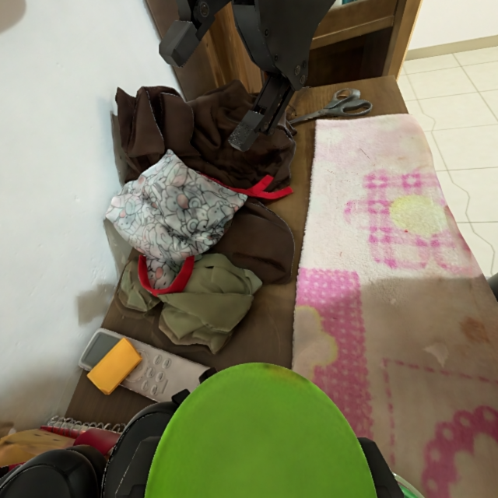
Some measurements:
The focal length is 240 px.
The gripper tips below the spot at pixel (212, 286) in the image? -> Yes.
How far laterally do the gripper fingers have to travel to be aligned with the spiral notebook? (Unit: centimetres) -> It's 19.7 cm left.
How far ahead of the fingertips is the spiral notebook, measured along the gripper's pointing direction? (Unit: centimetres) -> 13.3 cm in the pointing direction.
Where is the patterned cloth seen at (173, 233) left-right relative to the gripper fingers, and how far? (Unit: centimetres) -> It's 9.5 cm left.
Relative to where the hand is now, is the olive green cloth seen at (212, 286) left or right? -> For the olive green cloth seen at (212, 286), it's left.
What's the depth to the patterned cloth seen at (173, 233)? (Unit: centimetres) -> 29.2 cm or so.
